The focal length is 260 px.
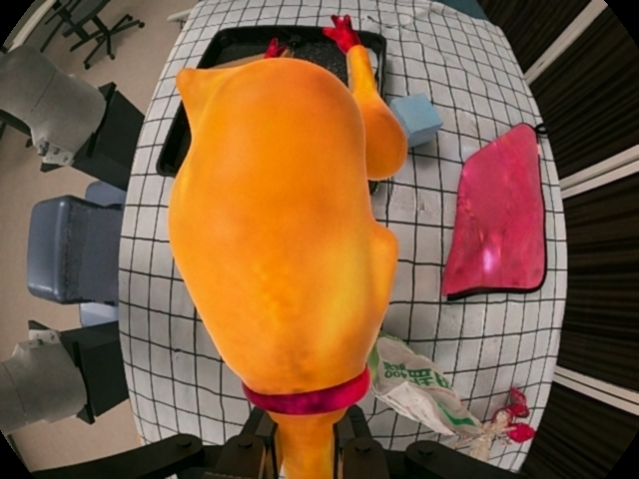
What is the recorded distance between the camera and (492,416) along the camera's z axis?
26.3 cm

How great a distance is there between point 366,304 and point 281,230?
0.033m

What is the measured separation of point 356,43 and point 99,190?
0.977m

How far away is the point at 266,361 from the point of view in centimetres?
5.9

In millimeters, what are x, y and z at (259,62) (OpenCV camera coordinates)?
(-17, -49, 58)

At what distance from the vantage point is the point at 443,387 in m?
0.177

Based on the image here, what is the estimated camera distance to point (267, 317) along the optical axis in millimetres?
57

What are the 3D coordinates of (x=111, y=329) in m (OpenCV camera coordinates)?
(-0.487, 0.212, 0.435)

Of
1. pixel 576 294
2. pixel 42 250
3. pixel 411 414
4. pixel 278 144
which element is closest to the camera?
pixel 278 144

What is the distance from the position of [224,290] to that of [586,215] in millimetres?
753

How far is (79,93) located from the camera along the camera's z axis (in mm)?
255

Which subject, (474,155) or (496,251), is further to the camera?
(474,155)

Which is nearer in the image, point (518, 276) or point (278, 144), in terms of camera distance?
point (278, 144)

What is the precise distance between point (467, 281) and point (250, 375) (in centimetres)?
27.6

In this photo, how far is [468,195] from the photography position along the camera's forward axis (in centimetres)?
29.6

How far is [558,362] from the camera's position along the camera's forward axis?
1.405 ft

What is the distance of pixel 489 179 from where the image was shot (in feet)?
0.984
